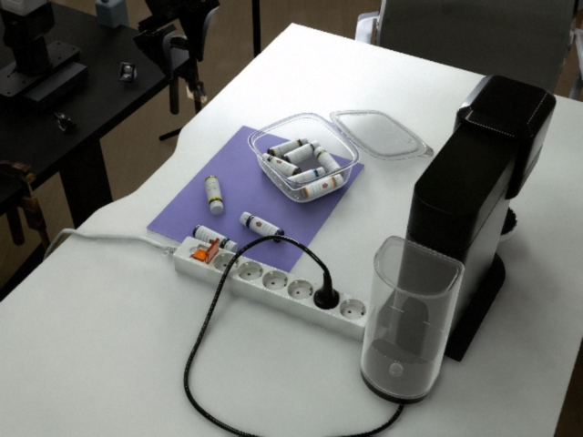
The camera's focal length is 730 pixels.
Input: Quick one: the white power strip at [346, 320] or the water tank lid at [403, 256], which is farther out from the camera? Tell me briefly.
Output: The white power strip.
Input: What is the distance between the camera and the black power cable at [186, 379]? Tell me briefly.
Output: About 101.0 centimeters from the camera.
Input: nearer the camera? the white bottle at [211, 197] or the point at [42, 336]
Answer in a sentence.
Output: The point at [42, 336] is nearer the lens.
